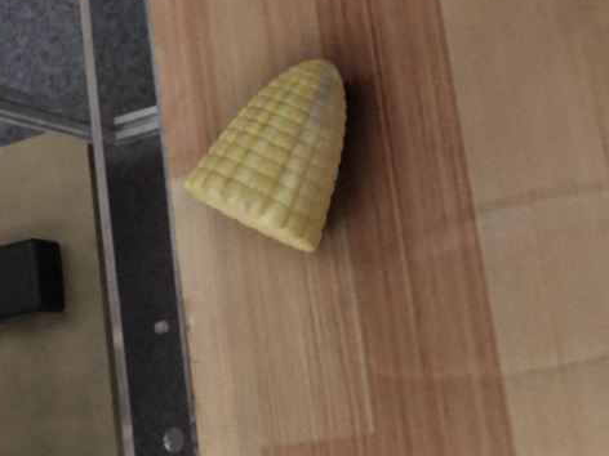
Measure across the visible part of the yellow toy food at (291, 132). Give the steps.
Actual size ≈ 4.1 cm
Endpoints: (245, 225), (327, 60)
Apparent size = sqrt((327 - 245)^2 + (225 - 60)^2) = 184 px
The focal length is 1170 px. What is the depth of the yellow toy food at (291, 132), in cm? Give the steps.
Distance from the camera = focal length * actual size / apparent size = 1170 * 4.1 / 184 = 26.1 cm
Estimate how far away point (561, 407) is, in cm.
23.6
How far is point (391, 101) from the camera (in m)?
0.266
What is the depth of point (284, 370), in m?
0.271
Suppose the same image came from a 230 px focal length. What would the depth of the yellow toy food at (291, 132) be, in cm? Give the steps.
Distance from the camera = focal length * actual size / apparent size = 230 * 4.1 / 184 = 5.1 cm
